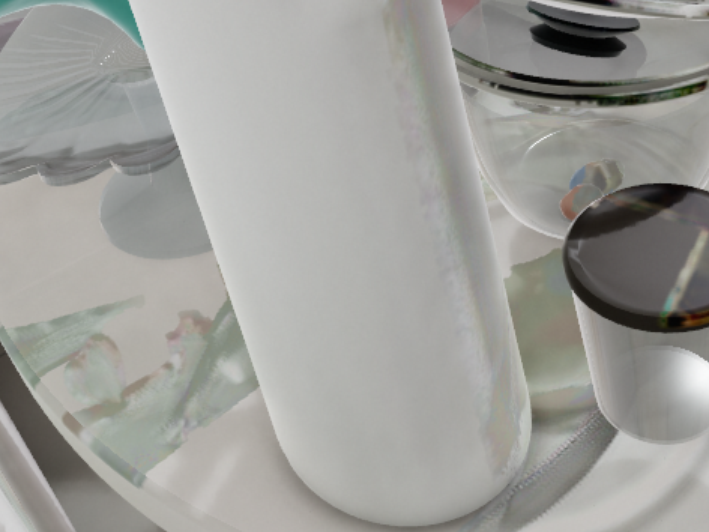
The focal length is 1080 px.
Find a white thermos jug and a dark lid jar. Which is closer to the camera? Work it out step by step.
White thermos jug: at (304, 111), depth ~ 31.7 cm
Dark lid jar: at (678, 313), depth ~ 37.7 cm
Compare the depths: 31.7 < 37.7
Answer: white thermos jug
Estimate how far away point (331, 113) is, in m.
0.32
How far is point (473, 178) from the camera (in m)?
0.37
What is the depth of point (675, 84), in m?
0.45
